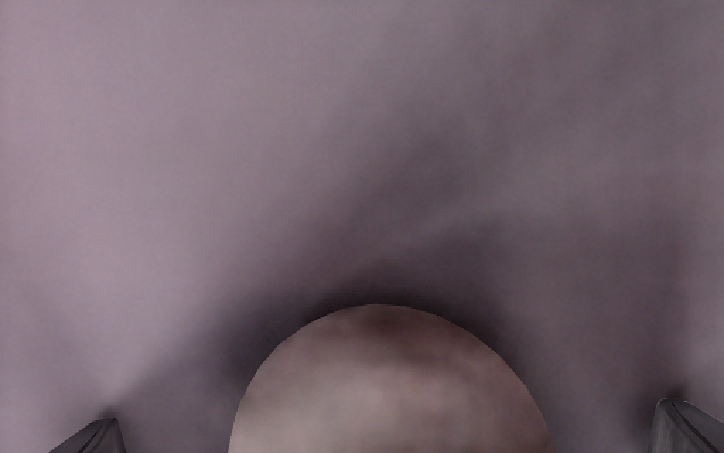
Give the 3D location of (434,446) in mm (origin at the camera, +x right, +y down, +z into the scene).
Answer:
(7, 22, 72)

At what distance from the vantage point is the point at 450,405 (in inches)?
2.89

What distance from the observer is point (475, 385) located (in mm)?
75

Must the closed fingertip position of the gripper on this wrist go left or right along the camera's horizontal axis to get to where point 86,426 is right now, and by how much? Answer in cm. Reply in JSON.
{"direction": "left", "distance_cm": 3.8}

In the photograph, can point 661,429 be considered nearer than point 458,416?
No

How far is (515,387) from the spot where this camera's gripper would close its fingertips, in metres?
0.026

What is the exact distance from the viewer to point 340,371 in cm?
7.5

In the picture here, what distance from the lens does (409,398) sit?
7.3cm

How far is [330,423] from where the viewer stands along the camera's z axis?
0.073 meters

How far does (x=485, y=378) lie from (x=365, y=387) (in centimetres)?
1.3

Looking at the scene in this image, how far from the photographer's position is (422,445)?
0.072 m

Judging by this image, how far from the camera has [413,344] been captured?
76 mm

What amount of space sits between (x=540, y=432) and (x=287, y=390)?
0.028m

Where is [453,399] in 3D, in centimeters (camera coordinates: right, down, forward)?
(0.9, 1.8, 7.4)

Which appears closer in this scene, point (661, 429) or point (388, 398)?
point (388, 398)

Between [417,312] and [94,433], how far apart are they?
0.044 m

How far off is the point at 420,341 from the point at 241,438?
0.023m

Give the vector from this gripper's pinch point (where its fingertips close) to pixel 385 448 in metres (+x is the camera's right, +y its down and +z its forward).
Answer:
(-0.001, -0.008, -0.026)

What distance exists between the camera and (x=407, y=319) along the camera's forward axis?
7.9 centimetres

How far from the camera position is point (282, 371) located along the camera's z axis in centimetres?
7.9

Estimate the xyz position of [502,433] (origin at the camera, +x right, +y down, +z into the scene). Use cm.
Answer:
(1.4, 2.1, 7.5)
